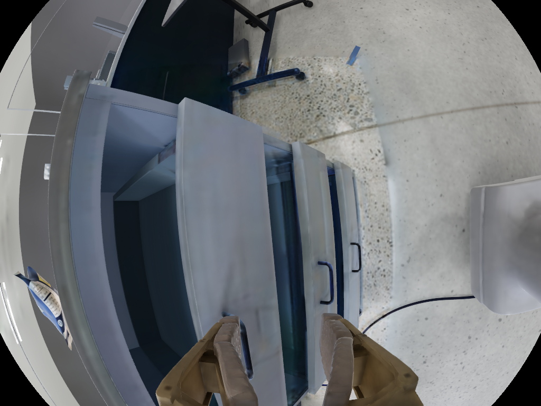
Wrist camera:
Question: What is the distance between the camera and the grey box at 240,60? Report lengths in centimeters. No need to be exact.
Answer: 116 centimeters

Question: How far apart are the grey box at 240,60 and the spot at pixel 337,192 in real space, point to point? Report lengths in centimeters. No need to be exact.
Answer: 116 centimeters

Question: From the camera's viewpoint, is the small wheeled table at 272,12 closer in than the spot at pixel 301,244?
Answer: no

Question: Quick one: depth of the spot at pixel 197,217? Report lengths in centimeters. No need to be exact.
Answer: 21 centimeters

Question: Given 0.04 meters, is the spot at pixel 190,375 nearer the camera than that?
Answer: no

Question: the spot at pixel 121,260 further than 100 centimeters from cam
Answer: no

